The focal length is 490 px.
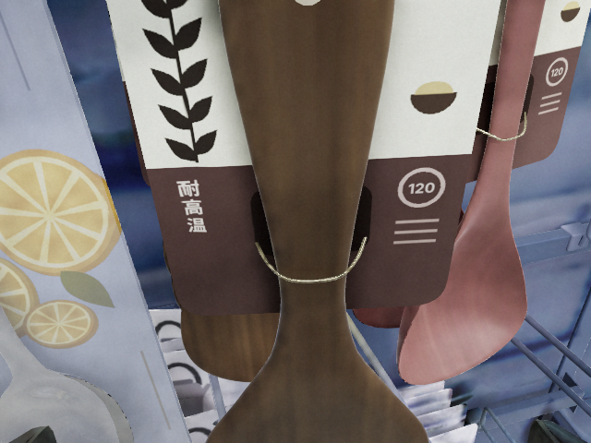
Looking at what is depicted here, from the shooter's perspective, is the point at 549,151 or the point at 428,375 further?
the point at 428,375

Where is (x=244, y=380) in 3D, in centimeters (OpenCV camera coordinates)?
(-2.7, 8.4, 25.8)

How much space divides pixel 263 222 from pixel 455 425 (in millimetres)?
295

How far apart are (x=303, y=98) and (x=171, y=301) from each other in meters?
0.411

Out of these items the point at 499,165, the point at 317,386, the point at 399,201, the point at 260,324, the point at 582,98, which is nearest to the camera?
the point at 399,201

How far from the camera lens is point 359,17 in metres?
0.082

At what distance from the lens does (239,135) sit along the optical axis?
102 millimetres

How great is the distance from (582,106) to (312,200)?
467 millimetres

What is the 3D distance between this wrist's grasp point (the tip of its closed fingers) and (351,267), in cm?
4.3

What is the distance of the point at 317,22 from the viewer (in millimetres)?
83

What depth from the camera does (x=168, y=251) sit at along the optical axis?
0.118 meters

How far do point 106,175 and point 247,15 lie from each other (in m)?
0.336

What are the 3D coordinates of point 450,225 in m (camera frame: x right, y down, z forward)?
(0.037, 0.001, 0.117)

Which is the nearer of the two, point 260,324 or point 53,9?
point 260,324

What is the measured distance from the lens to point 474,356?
25.6 centimetres

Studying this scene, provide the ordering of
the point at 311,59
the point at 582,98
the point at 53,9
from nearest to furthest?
the point at 311,59 < the point at 53,9 < the point at 582,98

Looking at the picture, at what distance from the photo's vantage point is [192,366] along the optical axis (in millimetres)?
395

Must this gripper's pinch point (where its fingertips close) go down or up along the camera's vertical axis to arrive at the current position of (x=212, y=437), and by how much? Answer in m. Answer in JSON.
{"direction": "down", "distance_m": 0.023}

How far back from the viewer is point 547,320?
0.646 meters

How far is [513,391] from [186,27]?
0.774 metres

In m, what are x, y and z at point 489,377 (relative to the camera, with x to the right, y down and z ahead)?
(0.271, 0.218, 0.685)

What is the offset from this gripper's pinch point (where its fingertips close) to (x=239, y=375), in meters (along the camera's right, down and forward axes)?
(-0.028, 0.037, 0.165)

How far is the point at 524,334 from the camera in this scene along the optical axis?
0.650 metres

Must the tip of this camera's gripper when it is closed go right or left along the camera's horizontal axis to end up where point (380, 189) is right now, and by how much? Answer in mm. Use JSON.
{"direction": "right", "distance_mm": 20}

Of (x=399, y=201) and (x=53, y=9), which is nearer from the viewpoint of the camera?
(x=399, y=201)

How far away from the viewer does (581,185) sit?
52.7 cm

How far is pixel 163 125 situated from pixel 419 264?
0.069m
